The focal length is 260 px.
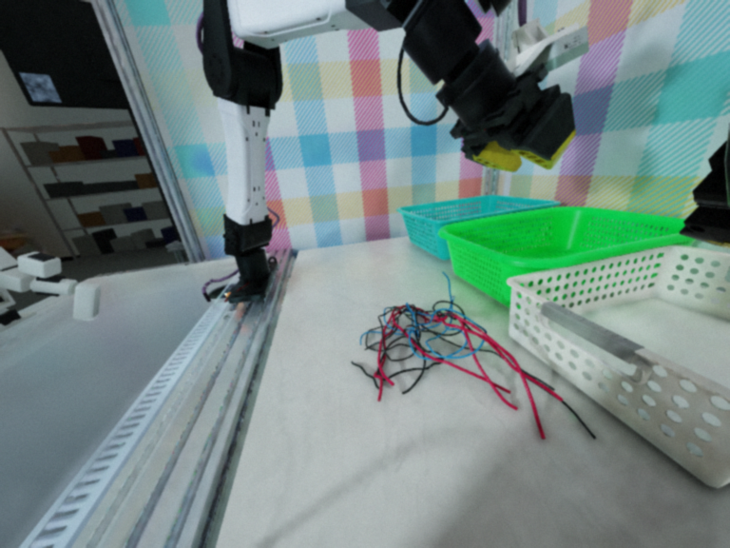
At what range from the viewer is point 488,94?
0.247 m

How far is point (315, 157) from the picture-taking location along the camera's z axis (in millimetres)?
796

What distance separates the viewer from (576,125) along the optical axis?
1.989 ft

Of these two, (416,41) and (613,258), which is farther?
(613,258)

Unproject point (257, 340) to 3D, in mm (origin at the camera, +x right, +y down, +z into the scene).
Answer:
(-169, 103, 400)

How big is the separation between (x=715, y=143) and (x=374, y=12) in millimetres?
564

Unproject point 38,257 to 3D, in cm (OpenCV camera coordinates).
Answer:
(-58.6, -3.0, 45.9)

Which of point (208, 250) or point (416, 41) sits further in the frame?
point (208, 250)

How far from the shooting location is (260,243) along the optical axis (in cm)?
53.2

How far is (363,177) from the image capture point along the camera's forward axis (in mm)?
842

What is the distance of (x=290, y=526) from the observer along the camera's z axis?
183 millimetres

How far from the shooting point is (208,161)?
2.470 feet

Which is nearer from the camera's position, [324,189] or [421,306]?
[421,306]

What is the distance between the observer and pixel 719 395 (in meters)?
0.156

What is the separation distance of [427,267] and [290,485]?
0.482 metres

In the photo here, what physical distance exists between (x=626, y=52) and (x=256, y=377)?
87.8 centimetres

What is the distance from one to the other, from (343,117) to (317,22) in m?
0.518
